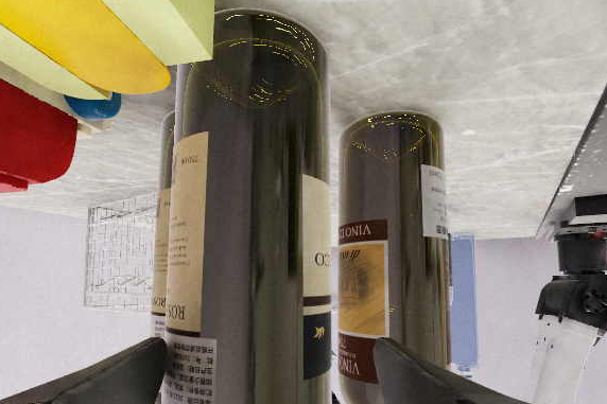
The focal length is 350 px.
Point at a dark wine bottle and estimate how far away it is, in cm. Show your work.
Pixel: (269, 155)
Edge pixels: (166, 299), (331, 299)
Size in pixels = 331 - 166 = 165 px
Real size ~ 6.8 cm
Distance = focal length * real size / size in pixels = 350 * 6.8 / 165 = 14.4 cm
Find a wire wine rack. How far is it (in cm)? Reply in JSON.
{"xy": [86, 301], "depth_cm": 50.6}
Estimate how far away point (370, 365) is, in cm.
21.2
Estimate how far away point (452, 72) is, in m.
0.188
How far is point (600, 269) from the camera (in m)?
0.525
